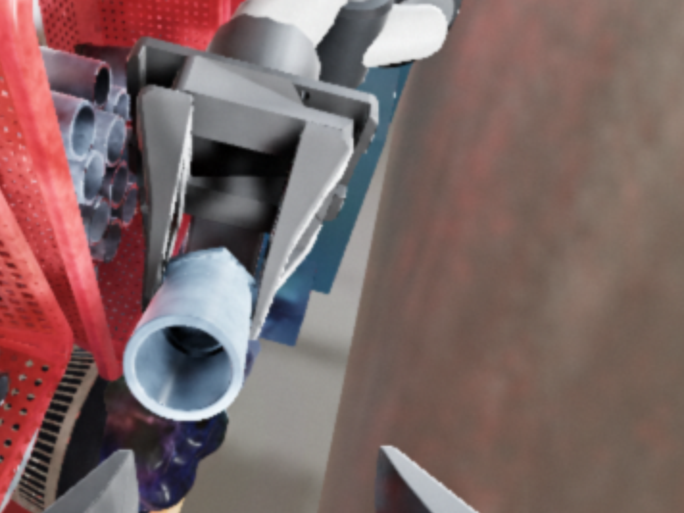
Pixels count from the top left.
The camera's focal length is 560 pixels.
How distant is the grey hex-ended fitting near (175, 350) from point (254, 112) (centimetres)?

about 9.4 cm

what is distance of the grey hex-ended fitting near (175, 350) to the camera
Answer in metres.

about 0.180 m

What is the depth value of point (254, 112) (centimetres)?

about 21.3 cm

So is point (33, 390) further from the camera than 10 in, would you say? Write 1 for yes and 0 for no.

1

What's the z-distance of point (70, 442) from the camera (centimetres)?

about 45.9 cm

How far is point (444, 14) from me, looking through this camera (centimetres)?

about 34.7 cm

